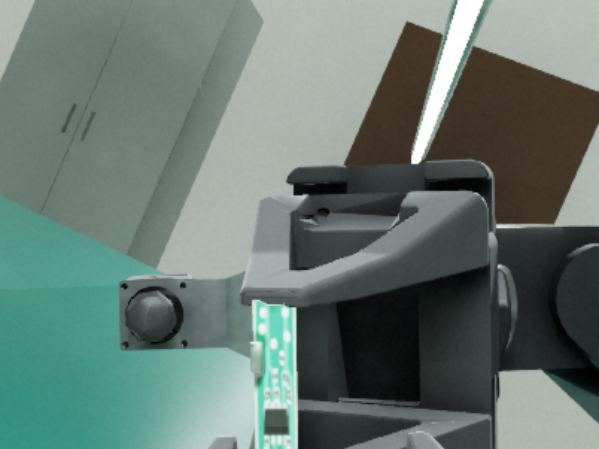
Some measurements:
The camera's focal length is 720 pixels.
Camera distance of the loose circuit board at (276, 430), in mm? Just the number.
143
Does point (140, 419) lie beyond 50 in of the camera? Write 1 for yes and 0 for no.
0
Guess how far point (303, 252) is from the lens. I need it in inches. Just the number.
8.0
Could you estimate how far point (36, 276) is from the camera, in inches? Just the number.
36.2
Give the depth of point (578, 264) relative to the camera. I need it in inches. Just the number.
11.1
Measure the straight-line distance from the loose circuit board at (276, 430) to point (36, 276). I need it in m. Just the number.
0.846
